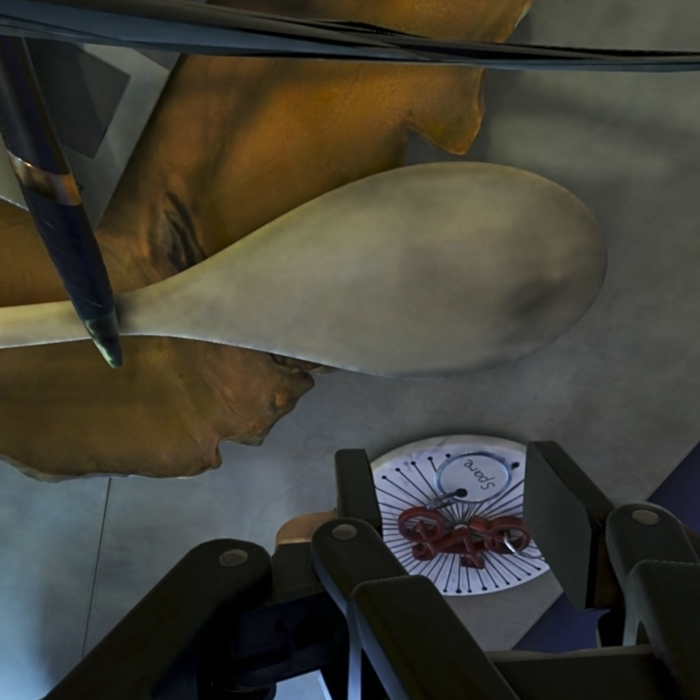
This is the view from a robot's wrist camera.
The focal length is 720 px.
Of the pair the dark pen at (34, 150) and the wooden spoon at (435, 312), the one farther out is the wooden spoon.
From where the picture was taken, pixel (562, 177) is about 21.7 cm away.
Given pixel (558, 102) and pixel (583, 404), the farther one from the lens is pixel (583, 404).
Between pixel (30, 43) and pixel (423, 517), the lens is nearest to pixel (30, 43).
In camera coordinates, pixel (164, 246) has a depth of 20.2 cm.
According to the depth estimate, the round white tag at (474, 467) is 28.4 cm from the camera.
